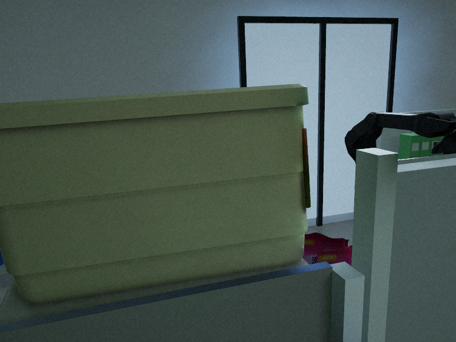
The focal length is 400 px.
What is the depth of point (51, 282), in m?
0.53
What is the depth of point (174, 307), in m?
0.51
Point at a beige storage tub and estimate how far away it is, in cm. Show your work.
Pixel: (120, 212)
Edges: (126, 94), (139, 287)
Apparent size = sqrt((139 - 126)^2 + (287 - 94)^2) = 193 px
Real size: about 26.4 cm
Depth = focal length * real size / apparent size = 400 * 26.4 / 193 = 54.7 cm
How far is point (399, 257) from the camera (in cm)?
57.4
